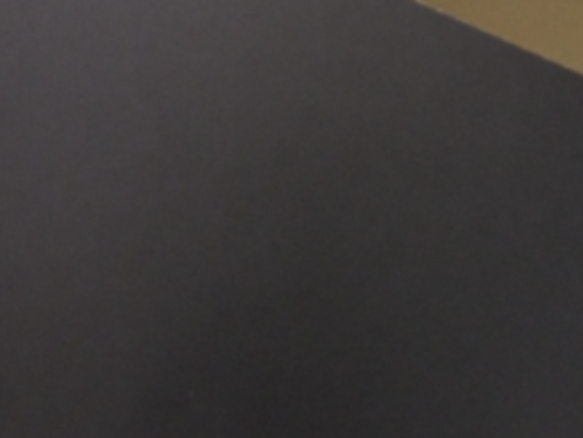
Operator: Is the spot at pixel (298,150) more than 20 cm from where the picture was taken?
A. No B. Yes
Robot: B. Yes
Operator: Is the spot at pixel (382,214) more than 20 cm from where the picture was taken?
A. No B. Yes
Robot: B. Yes
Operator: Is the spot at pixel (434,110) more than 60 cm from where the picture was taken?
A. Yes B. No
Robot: B. No
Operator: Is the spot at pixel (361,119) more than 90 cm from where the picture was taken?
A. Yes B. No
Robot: B. No
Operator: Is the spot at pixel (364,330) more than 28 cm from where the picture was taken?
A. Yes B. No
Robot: A. Yes
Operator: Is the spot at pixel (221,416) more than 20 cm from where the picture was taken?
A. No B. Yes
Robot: B. Yes
